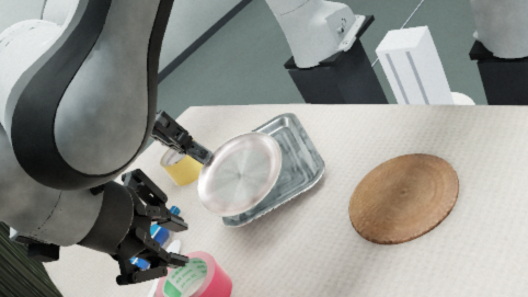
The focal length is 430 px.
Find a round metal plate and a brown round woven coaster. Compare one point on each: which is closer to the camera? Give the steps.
Round metal plate: pixel (231, 171), depth ≈ 63.0 cm
Brown round woven coaster: pixel (403, 201), depth ≈ 50.5 cm
Depths: 50.5 < 63.0
Closer to the camera: brown round woven coaster
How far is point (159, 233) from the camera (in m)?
0.732
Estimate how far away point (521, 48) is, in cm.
54.9
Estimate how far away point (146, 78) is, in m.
0.266
